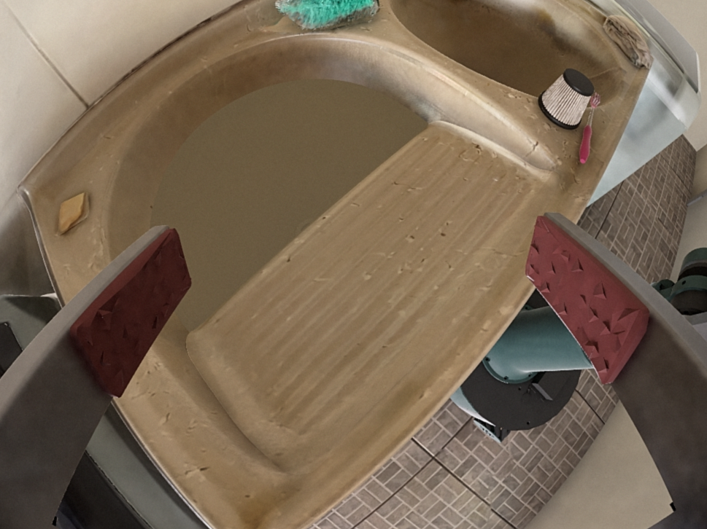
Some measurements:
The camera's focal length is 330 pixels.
| range to the surface at <111, 154> | 34 cm |
| measured depth of the pink toothbrush at <594, 98> | 36 cm |
| dist the surface at <523, 335> to the surface at <229, 71> | 82 cm |
| the beige rag at <619, 30> ↔ the pink toothbrush at <594, 98> distance | 34 cm |
| the green scrub brush at <318, 1> depth from viewpoint | 37 cm |
| range to the beige rag at <619, 30> | 41 cm |
| the surface at <229, 71> distance from lens | 42 cm |
| depth reading for the surface at <553, 264> | 6 cm |
